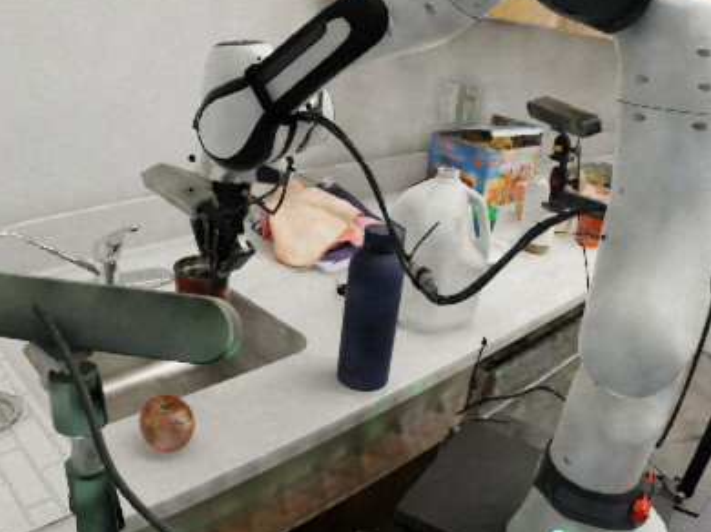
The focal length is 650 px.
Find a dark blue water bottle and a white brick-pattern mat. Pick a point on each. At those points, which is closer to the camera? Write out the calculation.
Dark blue water bottle: at (360, 354), depth ≈ 83.4 cm
White brick-pattern mat: at (15, 485), depth ≈ 63.4 cm
Comparison: 63.4 < 83.4
Closer to the camera: white brick-pattern mat
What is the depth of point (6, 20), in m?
0.893
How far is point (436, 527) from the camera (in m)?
0.750
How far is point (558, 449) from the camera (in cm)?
64.3
